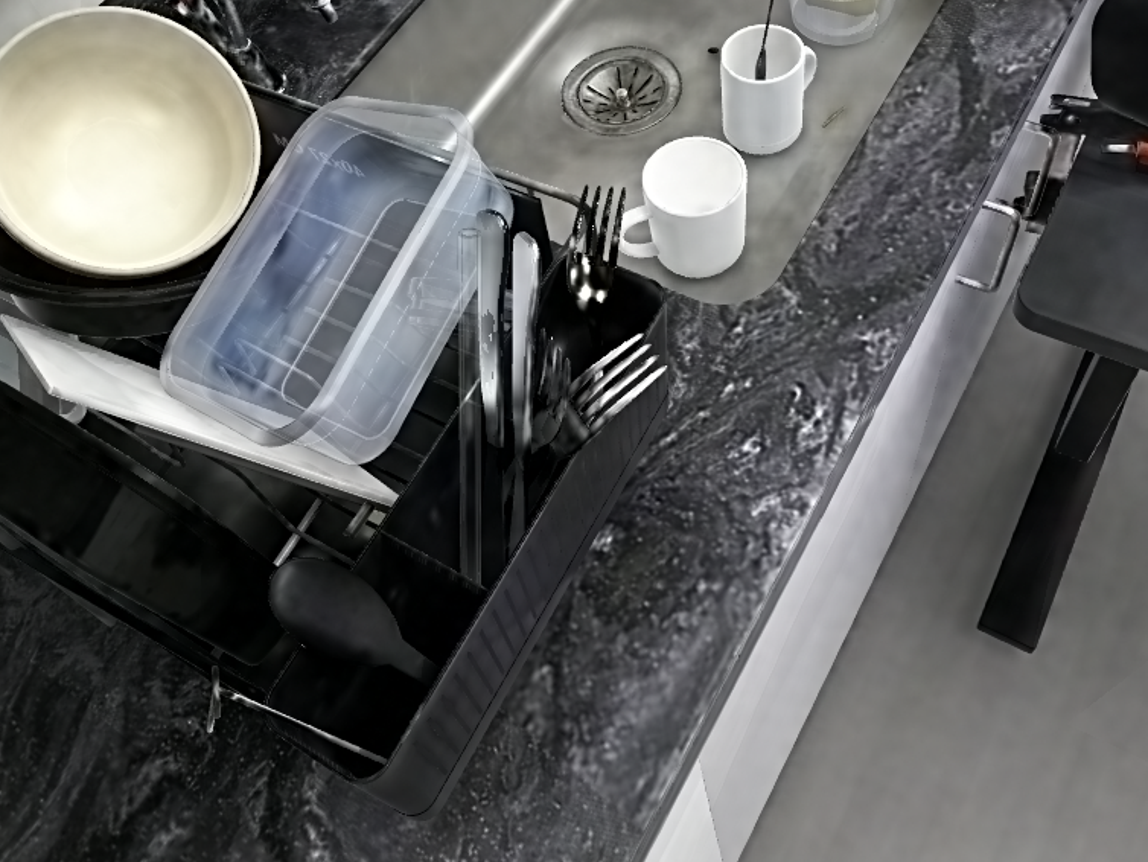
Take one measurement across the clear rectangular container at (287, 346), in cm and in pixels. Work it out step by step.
Actual span ≈ 18.1 cm
Edges: (252, 441), (436, 106)
Span in pixels = √((436 - 252)² + (441 - 106)²) = 382 px
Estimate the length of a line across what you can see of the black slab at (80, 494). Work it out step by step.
Actual span ≈ 4.6 cm
Edges: (47, 547), (111, 446)
Span in pixels = √((111 - 47)² + (547 - 446)²) = 120 px
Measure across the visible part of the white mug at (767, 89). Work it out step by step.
Actual span ≈ 6.9 cm
Edges: (721, 89), (805, 89)
Span in pixels = 805 - 721 = 84 px
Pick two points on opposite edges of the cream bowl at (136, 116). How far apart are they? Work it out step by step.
Actual span ≈ 15.2 cm
Edges: (113, 6), (113, 276)
Span in pixels = 276 - 6 = 270 px
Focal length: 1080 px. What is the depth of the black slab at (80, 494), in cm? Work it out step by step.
Depth = focal length × actual span / span in pixels = 1080 × 4.6 / 120 = 41.4 cm
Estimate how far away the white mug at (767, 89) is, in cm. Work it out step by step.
Depth = focal length × actual span / span in pixels = 1080 × 6.9 / 84 = 88.7 cm
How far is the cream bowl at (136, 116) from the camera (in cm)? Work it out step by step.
Depth = focal length × actual span / span in pixels = 1080 × 15.2 / 270 = 60.8 cm
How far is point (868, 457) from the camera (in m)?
0.847
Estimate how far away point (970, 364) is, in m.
1.447
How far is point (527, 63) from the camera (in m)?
1.042
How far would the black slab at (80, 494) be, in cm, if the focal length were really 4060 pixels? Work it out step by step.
Depth = focal length × actual span / span in pixels = 4060 × 4.6 / 120 = 155.6 cm
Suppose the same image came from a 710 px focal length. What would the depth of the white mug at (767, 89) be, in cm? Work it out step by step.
Depth = focal length × actual span / span in pixels = 710 × 6.9 / 84 = 58.3 cm
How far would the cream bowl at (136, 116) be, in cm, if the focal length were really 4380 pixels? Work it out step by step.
Depth = focal length × actual span / span in pixels = 4380 × 15.2 / 270 = 246.6 cm
